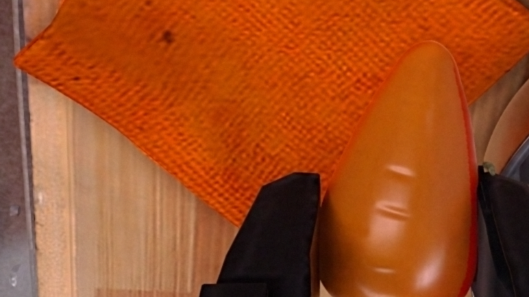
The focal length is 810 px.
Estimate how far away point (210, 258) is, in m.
0.251
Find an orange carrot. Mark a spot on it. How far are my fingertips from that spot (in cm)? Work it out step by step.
Where the fingertips would meet: pixel (395, 216), depth ≈ 16.4 cm
Orange carrot: pixel (407, 272), depth ≈ 14.5 cm
Ahead = object depth − fingertip depth = 14.5 − 16.4 = -1.9 cm
Right of the fingertips ≈ 0.1 cm
Down from the fingertips ≈ 0.6 cm
Straight-line distance = √(ahead² + right² + down²) = √((-1.9)² + 0.1² + 0.6²) = 2.0 cm
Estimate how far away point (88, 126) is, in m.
0.232
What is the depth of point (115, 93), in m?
0.211
